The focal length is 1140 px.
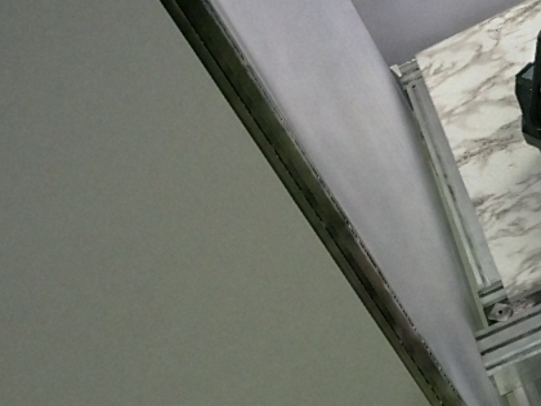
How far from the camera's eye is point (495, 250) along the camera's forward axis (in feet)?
5.889

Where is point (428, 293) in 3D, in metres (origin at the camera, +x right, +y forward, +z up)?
(0.202, 1.449, -0.115)

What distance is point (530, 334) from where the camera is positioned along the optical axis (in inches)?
65.41

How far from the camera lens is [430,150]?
2064 millimetres

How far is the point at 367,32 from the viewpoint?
2.213 meters

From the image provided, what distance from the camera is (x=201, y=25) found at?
3.133 feet

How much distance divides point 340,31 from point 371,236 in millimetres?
653

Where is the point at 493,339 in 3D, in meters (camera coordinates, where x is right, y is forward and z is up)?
(0.332, 1.676, -0.203)

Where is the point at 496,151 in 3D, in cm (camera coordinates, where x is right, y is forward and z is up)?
(39.1, 195.3, 8.9)

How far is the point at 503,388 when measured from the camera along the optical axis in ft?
5.260

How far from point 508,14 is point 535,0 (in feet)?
0.192

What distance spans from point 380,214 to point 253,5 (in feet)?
1.060

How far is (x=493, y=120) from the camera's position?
2.012 m

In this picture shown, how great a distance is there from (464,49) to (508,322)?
700mm

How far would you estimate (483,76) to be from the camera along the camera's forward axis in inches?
83.13

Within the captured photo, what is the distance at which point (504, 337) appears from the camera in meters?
1.670
